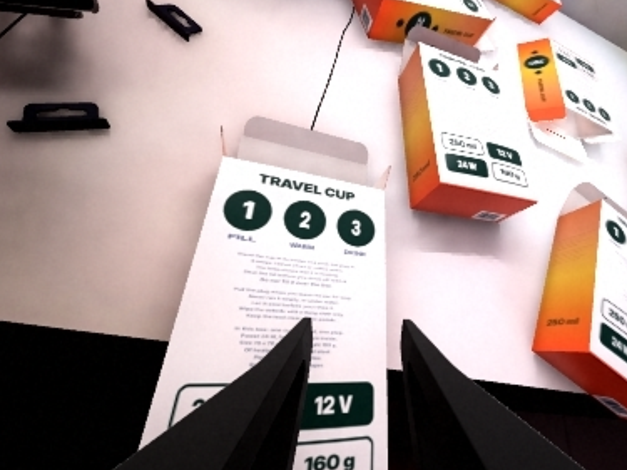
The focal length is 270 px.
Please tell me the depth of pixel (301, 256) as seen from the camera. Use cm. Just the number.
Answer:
17.5
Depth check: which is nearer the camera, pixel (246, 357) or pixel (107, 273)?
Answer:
pixel (246, 357)
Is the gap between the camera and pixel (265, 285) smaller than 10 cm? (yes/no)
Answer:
No
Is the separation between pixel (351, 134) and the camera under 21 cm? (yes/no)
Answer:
No
